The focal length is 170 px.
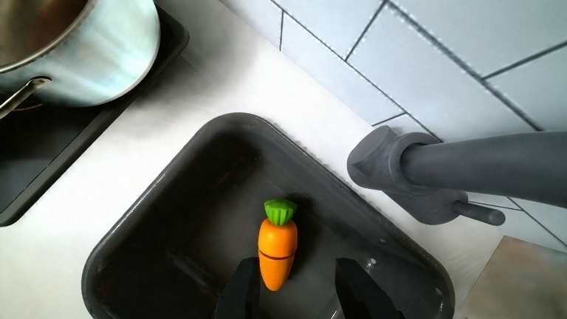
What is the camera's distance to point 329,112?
0.452 feet

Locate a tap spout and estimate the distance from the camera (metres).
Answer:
(528, 177), 0.045 metres

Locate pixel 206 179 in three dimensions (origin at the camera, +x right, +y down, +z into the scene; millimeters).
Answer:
(-74, 19, 160)

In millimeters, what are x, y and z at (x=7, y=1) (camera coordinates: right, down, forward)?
(-193, -110, 117)

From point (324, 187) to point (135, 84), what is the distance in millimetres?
157

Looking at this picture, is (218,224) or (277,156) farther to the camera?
(218,224)

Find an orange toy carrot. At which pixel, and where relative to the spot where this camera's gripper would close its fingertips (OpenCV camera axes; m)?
(277, 272), offset (-0.015, 0.025, 0.034)

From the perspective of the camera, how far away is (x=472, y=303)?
130mm

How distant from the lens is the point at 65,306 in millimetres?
115

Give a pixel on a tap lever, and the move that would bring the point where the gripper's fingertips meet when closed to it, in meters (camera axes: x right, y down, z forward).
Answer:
(453, 210), offset (0.085, -0.048, -0.023)

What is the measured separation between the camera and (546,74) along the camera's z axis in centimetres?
5.4

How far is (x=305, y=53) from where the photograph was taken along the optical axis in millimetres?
121

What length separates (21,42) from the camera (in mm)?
120

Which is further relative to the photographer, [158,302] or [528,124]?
[158,302]

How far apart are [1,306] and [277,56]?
26.2 centimetres

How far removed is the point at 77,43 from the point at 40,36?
0.10m

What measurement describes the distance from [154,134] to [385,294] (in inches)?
6.98

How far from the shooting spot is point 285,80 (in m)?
0.14

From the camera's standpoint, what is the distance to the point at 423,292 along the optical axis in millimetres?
140

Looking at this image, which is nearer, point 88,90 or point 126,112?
point 88,90
